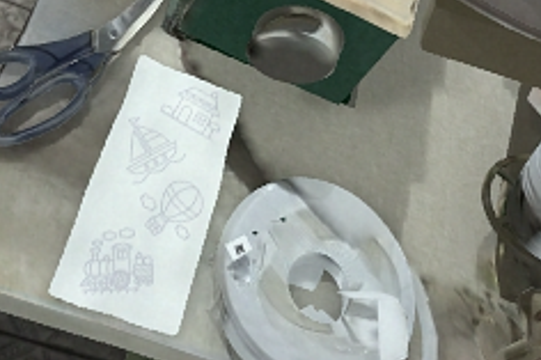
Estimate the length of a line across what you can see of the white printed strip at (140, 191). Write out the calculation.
True size ≈ 9.3 cm
Edges: (94, 174), (210, 218)
Size in the image = √((210 - 94)² + (218 - 174)²) = 124 px
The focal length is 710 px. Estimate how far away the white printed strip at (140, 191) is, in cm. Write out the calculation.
Depth = focal length · true size / size in the image = 710 · 9.3 / 124 = 53.3 cm
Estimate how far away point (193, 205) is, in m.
0.540
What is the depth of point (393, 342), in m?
0.509
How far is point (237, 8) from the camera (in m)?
0.563
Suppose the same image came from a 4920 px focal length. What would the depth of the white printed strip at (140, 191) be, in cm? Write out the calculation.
Depth = focal length · true size / size in the image = 4920 · 9.3 / 124 = 369.0 cm
